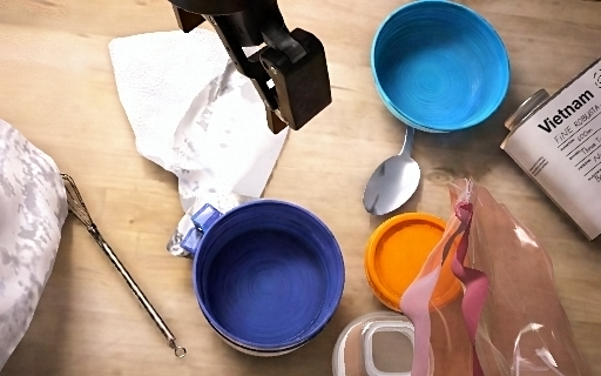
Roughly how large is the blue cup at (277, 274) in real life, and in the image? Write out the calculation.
Actual size ≈ 10.9 cm
Edges: (192, 277), (344, 272)
Size in pixels = sqrt((344 - 192)^2 + (277 - 272)^2) = 152 px
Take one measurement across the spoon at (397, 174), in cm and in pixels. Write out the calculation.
Actual size ≈ 3.6 cm
Edges: (381, 163), (416, 188)
Size in pixels = sqrt((416 - 381)^2 + (188 - 163)^2) = 43 px
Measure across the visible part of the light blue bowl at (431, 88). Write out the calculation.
Actual size ≈ 11.2 cm
Edges: (372, 66), (509, 66)
Size in pixels = 509 - 372 = 137 px
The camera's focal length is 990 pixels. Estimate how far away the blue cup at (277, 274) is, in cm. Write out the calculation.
Depth = focal length * actual size / size in pixels = 990 * 10.9 / 152 = 71.0 cm
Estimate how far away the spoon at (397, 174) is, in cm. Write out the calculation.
Depth = focal length * actual size / size in pixels = 990 * 3.6 / 43 = 82.9 cm
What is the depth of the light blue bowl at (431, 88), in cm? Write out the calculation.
Depth = focal length * actual size / size in pixels = 990 * 11.2 / 137 = 80.9 cm
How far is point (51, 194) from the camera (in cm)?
75.5
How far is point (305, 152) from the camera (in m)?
0.820
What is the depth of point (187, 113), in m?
0.812
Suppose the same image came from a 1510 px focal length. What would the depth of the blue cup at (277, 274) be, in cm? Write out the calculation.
Depth = focal length * actual size / size in pixels = 1510 * 10.9 / 152 = 108.3 cm
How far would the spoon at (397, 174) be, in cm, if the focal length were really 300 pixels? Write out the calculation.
Depth = focal length * actual size / size in pixels = 300 * 3.6 / 43 = 25.1 cm
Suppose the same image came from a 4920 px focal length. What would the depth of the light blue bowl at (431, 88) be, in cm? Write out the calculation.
Depth = focal length * actual size / size in pixels = 4920 * 11.2 / 137 = 402.2 cm
